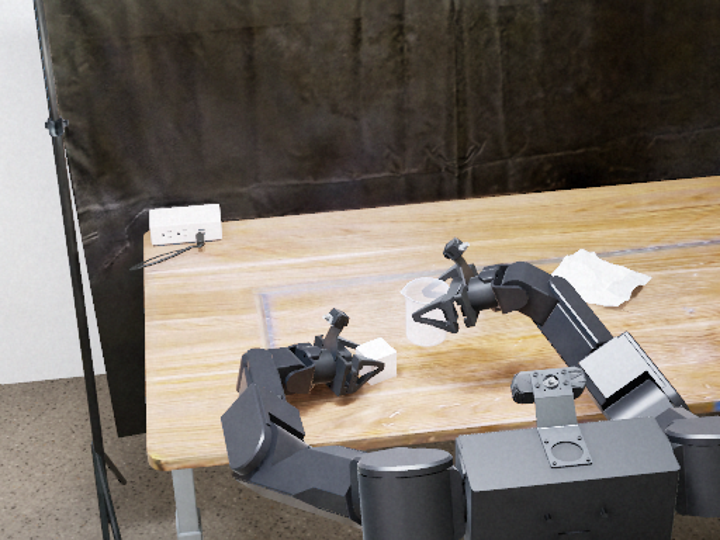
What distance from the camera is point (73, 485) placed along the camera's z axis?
3.634 meters

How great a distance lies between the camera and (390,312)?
8.835ft

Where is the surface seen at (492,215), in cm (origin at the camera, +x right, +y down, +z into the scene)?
(27.0, -11.0, 297.8)

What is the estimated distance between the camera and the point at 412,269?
281.6cm

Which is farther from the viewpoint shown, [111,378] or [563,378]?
[111,378]

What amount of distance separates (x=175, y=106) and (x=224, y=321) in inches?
17.49

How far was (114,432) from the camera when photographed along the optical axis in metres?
3.808

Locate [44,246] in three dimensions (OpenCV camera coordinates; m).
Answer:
(-0.814, -0.060, 3.788)

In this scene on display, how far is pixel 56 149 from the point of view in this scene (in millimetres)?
2774

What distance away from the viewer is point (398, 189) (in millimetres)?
3004

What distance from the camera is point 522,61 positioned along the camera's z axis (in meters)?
2.900

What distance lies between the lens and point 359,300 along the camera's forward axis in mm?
2731

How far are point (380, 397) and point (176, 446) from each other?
0.353 meters

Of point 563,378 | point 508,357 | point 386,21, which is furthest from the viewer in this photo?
point 386,21

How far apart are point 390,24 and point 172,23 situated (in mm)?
418

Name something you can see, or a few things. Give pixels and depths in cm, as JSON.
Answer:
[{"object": "white tissue", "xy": [589, 283], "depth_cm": 272.1}, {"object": "white power outlet box", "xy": [197, 228], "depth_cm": 289.8}, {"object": "small white box", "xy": [383, 349], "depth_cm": 250.8}, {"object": "clear measuring cup", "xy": [418, 335], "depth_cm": 244.8}]

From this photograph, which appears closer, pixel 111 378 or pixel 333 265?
pixel 333 265

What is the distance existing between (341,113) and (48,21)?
1.930ft
